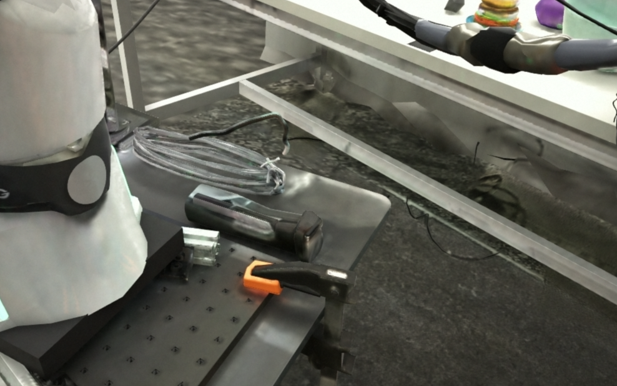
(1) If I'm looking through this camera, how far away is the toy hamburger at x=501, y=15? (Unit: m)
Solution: 0.979 m
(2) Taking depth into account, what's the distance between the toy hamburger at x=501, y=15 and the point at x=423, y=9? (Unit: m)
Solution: 0.177 m
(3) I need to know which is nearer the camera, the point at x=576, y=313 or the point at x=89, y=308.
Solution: the point at x=89, y=308
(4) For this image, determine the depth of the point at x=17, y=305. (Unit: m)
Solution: 0.425 m
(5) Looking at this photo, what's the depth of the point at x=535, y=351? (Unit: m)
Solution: 1.453 m
